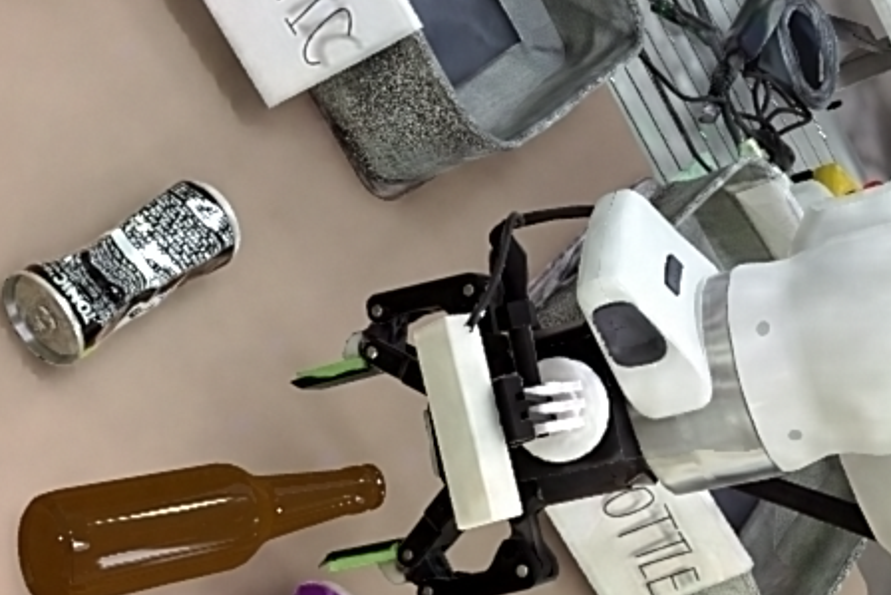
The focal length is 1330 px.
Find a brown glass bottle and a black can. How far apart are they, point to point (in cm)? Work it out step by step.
Brown glass bottle: at (156, 530), depth ≈ 61.7 cm
Black can: at (68, 303), depth ≈ 61.7 cm
Gap across the image ≈ 11.3 cm
Depth gap = 61.7 - 61.7 = 0.0 cm
Total distance = sqrt(gap across the image^2 + depth gap^2) = sqrt(11.3^2 + 0.0^2) = 11.3 cm
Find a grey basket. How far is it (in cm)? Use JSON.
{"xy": [412, 120], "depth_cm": 77.9}
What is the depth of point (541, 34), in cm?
96.1
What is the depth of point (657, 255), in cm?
53.1
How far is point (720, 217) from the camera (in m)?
1.00
